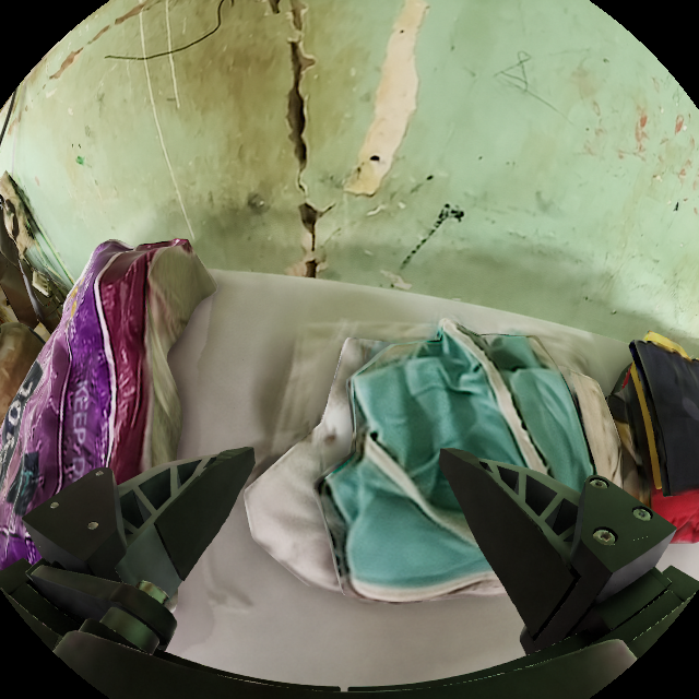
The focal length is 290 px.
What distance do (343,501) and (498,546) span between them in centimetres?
8.3

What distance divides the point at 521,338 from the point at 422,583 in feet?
0.58

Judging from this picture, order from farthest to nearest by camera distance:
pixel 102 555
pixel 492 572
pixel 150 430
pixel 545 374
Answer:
pixel 545 374
pixel 150 430
pixel 492 572
pixel 102 555

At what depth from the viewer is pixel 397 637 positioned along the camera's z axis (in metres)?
0.10

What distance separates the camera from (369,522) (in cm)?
12.2

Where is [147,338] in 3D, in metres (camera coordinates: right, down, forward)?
(-0.119, -0.007, 0.144)

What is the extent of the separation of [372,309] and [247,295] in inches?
4.65

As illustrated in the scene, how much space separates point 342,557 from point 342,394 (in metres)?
0.09

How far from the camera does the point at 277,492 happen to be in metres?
0.14

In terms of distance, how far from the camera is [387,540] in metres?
0.12

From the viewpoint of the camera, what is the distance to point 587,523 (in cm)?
3.7

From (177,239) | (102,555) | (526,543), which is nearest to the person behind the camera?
(102,555)

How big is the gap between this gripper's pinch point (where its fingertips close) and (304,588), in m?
0.09

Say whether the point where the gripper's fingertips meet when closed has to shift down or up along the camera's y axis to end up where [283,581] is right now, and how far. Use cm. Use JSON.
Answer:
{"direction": "down", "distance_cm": 8.2}

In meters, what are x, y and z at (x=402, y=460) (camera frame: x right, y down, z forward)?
(0.027, 0.056, 0.140)

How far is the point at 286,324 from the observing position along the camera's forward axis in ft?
0.78

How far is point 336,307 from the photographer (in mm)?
249

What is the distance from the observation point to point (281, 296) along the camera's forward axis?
25.8cm

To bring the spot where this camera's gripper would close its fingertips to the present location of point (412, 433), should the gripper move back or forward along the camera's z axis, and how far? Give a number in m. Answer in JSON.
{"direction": "forward", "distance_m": 0.035}

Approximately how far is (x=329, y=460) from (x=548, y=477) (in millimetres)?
108

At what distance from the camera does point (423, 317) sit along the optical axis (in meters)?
0.24

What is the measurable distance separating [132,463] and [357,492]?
11.7cm

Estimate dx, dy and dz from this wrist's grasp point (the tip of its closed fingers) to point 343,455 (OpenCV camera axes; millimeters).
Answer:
(-2, 7, 35)

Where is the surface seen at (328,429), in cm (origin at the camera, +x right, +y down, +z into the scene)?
(-1.2, 4.5, 15.8)

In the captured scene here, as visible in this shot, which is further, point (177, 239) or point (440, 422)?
point (177, 239)

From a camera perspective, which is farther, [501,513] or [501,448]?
[501,448]

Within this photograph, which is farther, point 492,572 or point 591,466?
point 591,466
